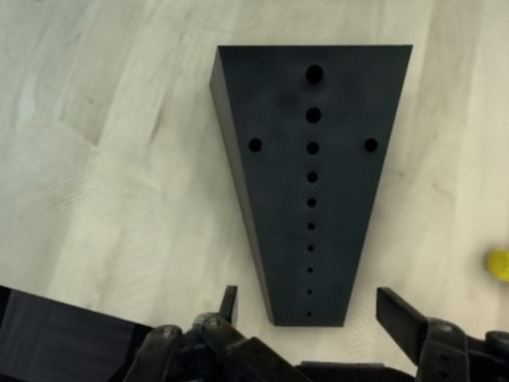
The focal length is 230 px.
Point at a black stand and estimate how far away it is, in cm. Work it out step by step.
Location: (280, 122)
Opposite edges: (310, 45), (310, 326)
Apparent size = 326 - 45 = 281 px
Actual size ≈ 19.1 cm
Depth = focal length · actual size / apparent size = 230 · 19.1 / 281 = 15.6 cm
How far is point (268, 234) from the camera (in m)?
0.16
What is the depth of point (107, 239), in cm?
18.2
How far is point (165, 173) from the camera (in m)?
0.19
